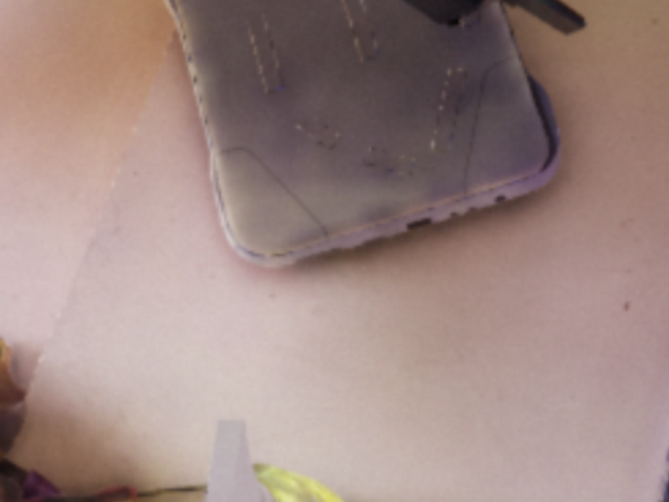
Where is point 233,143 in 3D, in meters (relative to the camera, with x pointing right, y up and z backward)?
(-0.062, 0.066, -1.014)

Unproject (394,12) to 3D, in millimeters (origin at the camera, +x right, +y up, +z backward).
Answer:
(37, 148, -1020)

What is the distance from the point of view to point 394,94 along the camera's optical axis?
39.49 inches

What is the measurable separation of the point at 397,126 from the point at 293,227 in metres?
0.087

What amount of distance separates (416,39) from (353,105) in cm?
5.6

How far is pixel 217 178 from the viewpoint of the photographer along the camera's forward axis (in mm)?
1017

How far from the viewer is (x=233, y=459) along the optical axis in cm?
76.6

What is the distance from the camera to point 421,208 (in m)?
0.983

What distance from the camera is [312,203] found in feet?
3.254

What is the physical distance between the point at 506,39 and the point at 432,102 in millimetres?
59

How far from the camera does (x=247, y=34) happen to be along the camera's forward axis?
1.035 metres

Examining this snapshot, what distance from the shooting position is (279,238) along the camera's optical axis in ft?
3.245

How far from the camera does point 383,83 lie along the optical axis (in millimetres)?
1007

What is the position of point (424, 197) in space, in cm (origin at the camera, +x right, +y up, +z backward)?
(5.3, 3.1, -98.0)

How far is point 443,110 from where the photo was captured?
99.3 centimetres
